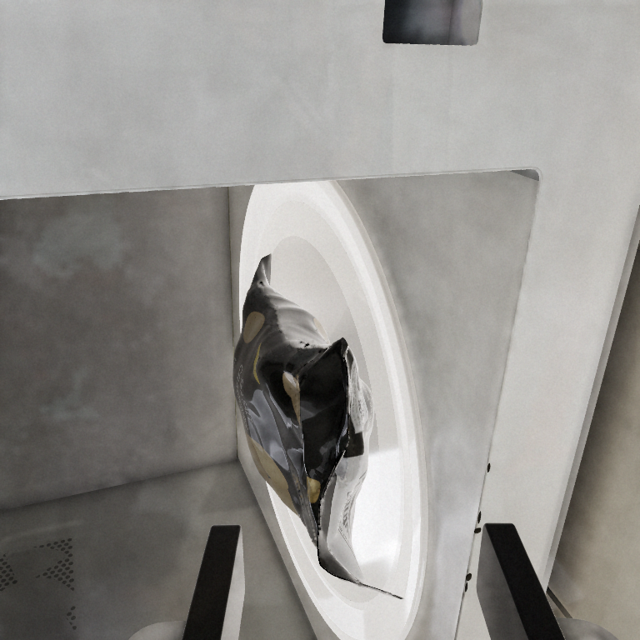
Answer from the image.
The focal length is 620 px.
What depth does the camera see the surface at column 368, row 102 at? In centimeters, please. Answer: About 13.3 centimetres
What depth does the camera see the black packet at pixel column 320, row 402 at? In centimeters, please. Answer: About 21.5 centimetres
What depth does the camera see the surface at column 586, row 72 at? In centimeters, please. Answer: About 15.0 centimetres
What depth does the camera see the surface at column 473, row 567 at? In centimeters, please. Answer: About 21.9 centimetres
What depth does the camera see the surface at column 242, row 551 at? In centimeters, please. Answer: About 14.7 centimetres
What depth does the camera see the surface at column 66, row 25 at? In centimeters, please. Answer: About 10.7 centimetres
quick q: the surface at column 81, row 431 farther from cam than the surface at column 29, row 127? Yes or no? Answer: Yes
